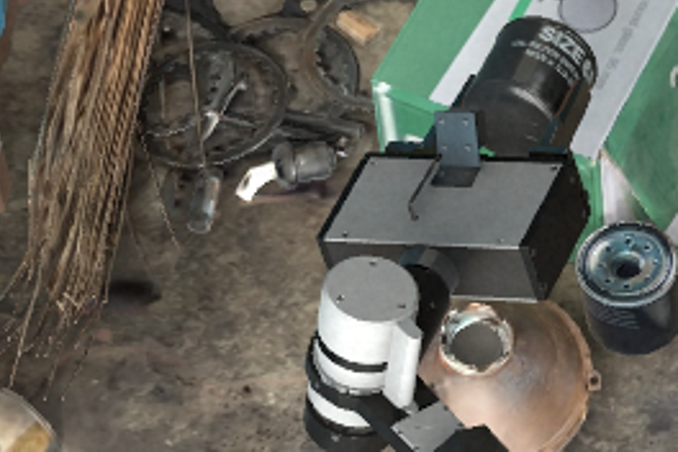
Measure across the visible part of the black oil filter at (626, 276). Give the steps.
Real span ≈ 9.0 cm
Opposite edges: (626, 220), (626, 356)
Span in pixels = 356 − 220 = 136 px
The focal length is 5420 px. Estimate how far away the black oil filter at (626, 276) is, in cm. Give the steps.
Depth = focal length × real span ÷ span in pixels = 5420 × 9.0 ÷ 136 = 358.7 cm
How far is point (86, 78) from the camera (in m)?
3.727
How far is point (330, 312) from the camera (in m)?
3.101
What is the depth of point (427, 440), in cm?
310.0
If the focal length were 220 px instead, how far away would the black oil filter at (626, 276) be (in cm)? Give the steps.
Depth = focal length × real span ÷ span in pixels = 220 × 9.0 ÷ 136 = 14.6 cm
